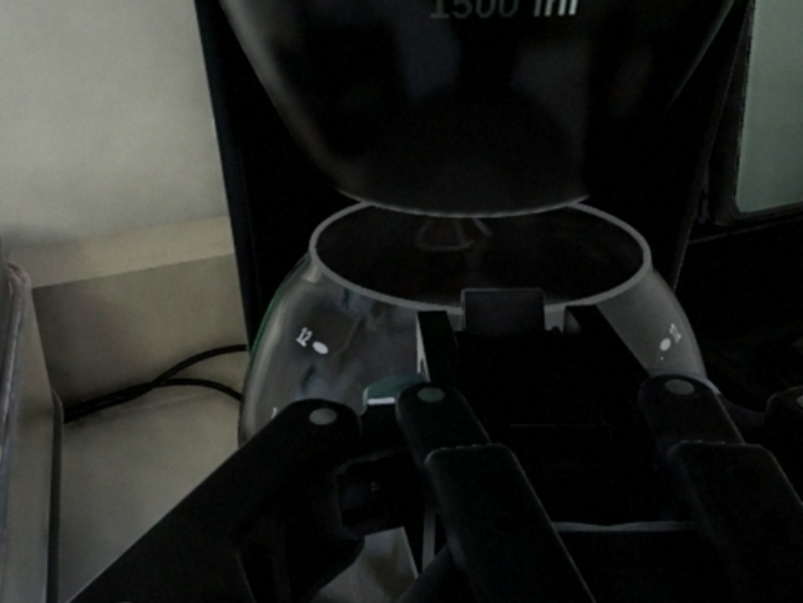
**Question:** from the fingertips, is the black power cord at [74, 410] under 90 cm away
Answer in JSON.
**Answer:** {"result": true}

